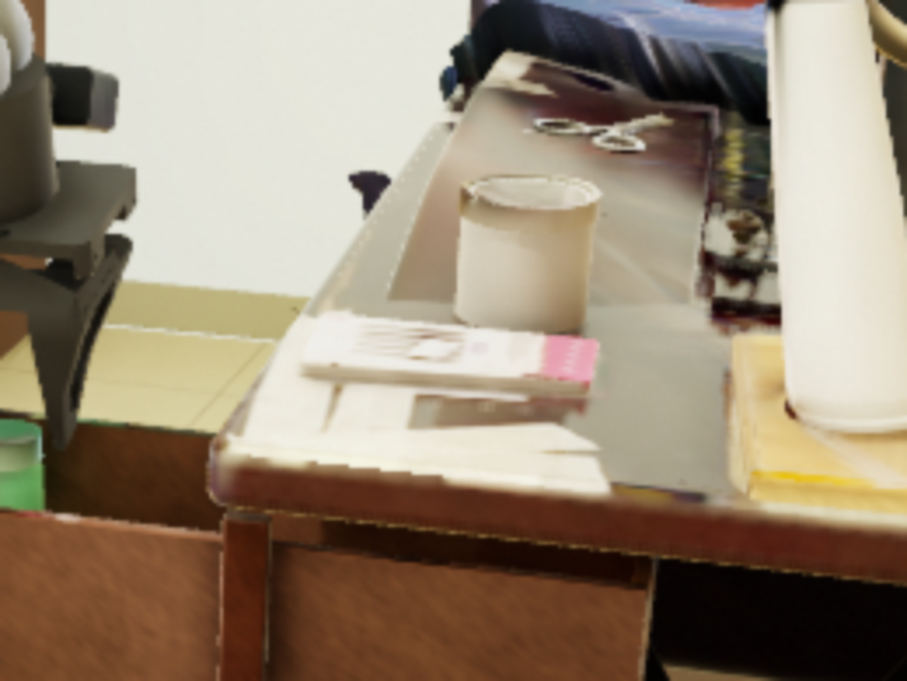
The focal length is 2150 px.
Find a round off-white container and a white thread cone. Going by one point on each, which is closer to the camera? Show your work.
Round off-white container: at (514, 288), depth ≈ 80.8 cm
White thread cone: at (856, 382), depth ≈ 68.6 cm
Comparison: 68.6 < 80.8
Closer: white thread cone
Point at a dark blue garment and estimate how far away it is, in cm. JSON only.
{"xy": [713, 54], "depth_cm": 110.7}
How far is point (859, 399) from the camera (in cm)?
68.7
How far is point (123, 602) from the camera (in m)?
0.763
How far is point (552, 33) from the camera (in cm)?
120.1
